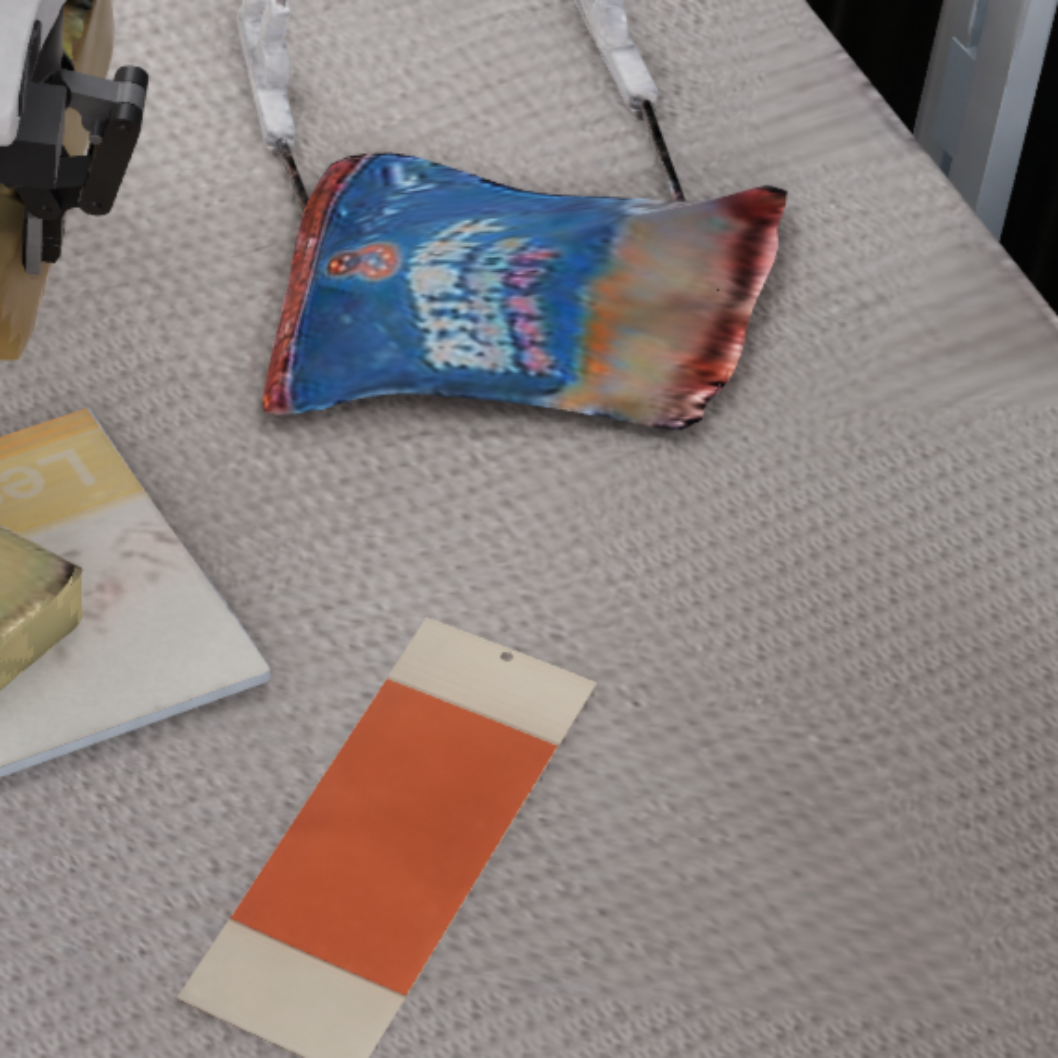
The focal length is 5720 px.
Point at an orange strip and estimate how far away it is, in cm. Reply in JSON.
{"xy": [327, 958], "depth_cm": 199.8}
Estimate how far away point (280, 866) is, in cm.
202.6
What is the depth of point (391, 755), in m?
2.07
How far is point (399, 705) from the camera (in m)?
2.08
